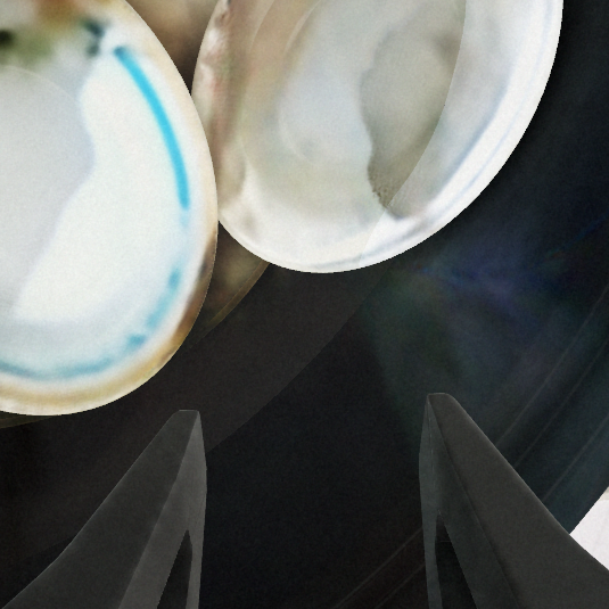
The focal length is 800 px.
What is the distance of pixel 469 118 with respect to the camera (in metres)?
0.250

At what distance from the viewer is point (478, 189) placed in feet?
0.820

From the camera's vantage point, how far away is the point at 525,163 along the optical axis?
24.5 cm

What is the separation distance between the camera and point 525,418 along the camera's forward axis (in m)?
0.221

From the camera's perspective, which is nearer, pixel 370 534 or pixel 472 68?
pixel 370 534

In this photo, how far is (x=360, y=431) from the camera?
245 millimetres

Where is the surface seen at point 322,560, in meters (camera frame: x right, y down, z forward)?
(0.005, 0.071, 0.223)

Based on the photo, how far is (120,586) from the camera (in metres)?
0.068

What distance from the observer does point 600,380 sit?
220mm

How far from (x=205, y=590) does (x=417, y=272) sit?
0.386 ft

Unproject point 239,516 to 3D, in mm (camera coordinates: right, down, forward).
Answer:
(-20, 64, 244)

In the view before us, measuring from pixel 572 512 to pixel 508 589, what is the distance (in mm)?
175

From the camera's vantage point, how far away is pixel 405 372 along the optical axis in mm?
248

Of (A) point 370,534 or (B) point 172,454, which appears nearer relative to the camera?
(B) point 172,454

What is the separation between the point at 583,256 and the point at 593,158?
2.9 cm

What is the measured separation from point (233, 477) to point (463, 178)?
12.0 centimetres

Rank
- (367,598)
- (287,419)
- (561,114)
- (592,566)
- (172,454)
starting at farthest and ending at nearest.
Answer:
(287,419), (561,114), (367,598), (172,454), (592,566)
